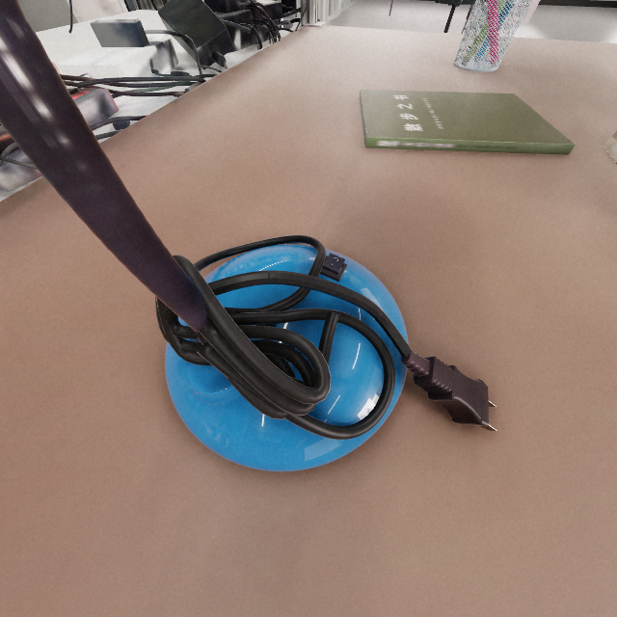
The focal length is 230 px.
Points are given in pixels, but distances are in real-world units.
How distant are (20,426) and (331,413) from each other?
0.534ft

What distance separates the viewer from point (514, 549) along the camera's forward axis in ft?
0.316

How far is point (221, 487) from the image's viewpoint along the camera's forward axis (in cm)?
10.7

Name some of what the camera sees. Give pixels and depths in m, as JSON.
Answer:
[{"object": "mesh pen holder", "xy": [483, 67], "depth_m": 0.441}, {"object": "green book", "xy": [463, 120], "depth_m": 0.302}]

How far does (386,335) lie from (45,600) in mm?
176

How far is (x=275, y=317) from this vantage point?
4.10 inches

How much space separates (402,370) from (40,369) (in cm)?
21.0

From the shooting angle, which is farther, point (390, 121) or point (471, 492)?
point (390, 121)

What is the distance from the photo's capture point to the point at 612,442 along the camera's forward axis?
0.117 m

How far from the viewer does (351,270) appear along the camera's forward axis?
0.465 feet

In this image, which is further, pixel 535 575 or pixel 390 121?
pixel 390 121

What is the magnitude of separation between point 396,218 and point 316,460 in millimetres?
201

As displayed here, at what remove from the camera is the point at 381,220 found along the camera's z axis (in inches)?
8.27

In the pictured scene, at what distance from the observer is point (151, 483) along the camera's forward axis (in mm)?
108

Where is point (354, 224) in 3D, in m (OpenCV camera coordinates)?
(0.041, -0.076, 0.207)

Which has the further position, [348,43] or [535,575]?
[348,43]

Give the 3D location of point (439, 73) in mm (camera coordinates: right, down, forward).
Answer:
(252, -452, 443)

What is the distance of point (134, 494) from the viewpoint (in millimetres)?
106
